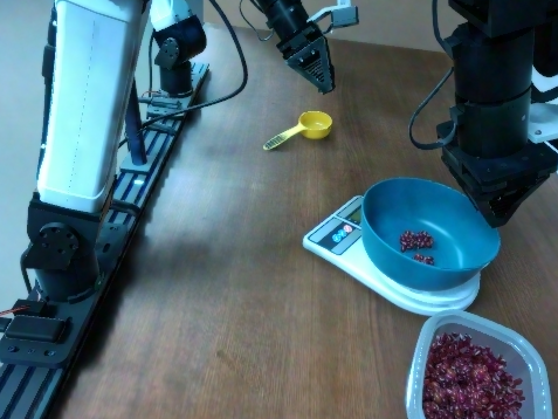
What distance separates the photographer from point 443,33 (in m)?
1.30

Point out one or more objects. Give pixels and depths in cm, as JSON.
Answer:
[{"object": "clear plastic container", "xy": [508, 339], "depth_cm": 45.0}, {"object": "yellow measuring scoop", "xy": [310, 125], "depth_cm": 87.4}]

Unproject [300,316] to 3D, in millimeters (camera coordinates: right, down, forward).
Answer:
(25, 130, 525)

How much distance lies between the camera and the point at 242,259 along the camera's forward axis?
1.919 feet

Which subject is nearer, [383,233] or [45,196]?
[45,196]

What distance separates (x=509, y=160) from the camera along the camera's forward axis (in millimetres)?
371

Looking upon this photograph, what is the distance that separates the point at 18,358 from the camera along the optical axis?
0.41 meters

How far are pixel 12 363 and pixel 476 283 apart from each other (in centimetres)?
52.7

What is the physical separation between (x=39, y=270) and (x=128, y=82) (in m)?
0.23

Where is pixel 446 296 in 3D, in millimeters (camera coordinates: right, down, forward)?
(202, 105, 525)

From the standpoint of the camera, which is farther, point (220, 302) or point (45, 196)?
point (220, 302)

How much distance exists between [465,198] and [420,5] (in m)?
0.91

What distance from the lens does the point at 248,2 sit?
4.183 feet

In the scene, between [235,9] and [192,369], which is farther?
[235,9]

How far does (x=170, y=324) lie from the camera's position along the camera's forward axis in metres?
0.49

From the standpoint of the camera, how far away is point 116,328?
0.48 meters

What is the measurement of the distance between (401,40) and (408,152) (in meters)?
0.63

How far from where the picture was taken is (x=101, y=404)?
1.378 ft
